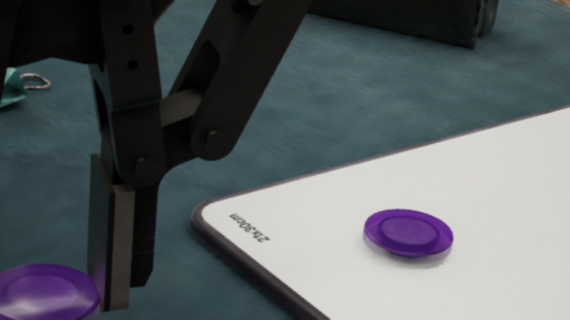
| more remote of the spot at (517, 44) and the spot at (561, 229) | The spot at (517, 44). |
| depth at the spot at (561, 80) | 618 millimeters. |
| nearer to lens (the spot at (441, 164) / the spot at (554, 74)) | The spot at (441, 164). |
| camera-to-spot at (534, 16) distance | 692 millimeters. |
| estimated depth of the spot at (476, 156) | 524 millimeters. |
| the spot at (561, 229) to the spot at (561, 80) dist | 156 millimeters. |
